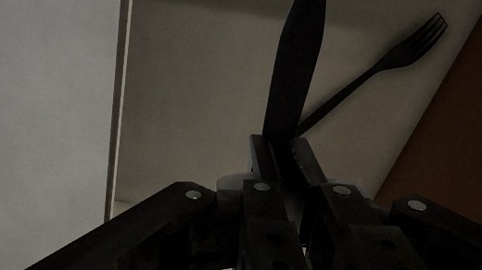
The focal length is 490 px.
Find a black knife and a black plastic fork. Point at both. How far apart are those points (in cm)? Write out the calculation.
Black knife: at (281, 107), depth ≈ 16.0 cm
Black plastic fork: at (391, 61), depth ≈ 37.1 cm
Difference in the image plane ≈ 13.4 cm
Depth difference = 37.1 - 16.0 = 21.1 cm
Straight-line distance = sqrt(difference in the image plane^2 + depth difference^2) = sqrt(13.4^2 + 21.1^2) = 25.0 cm
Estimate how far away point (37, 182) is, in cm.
24.0
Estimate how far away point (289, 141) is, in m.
0.164
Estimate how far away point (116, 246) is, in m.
0.104
